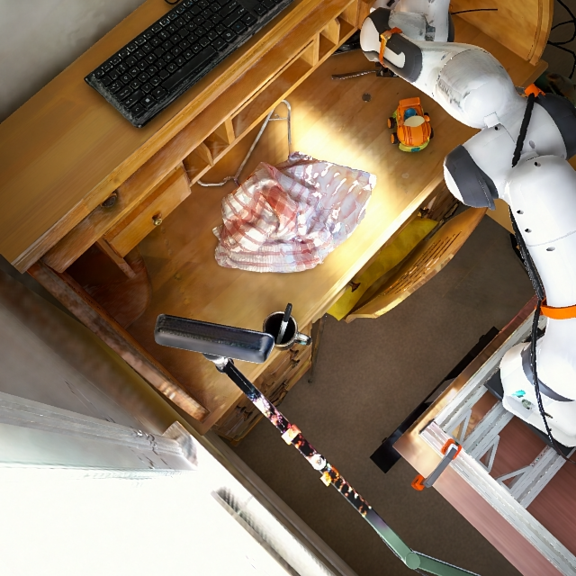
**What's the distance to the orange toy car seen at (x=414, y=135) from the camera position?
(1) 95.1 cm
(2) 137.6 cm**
(2) 137.6 cm

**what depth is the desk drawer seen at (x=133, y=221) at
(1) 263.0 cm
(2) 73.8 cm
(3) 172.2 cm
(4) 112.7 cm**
(4) 112.7 cm

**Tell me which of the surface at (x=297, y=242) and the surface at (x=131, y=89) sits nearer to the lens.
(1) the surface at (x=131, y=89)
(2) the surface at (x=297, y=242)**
(1) the surface at (x=131, y=89)

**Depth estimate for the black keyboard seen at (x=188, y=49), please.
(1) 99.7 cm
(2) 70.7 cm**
(1) 99.7 cm

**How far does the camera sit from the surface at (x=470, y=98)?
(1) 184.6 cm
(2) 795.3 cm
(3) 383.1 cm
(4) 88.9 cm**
(4) 88.9 cm

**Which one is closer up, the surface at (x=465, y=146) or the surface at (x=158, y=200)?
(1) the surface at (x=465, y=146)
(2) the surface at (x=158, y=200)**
(1) the surface at (x=465, y=146)

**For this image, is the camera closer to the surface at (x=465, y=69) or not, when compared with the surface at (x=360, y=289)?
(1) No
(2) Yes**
(2) Yes

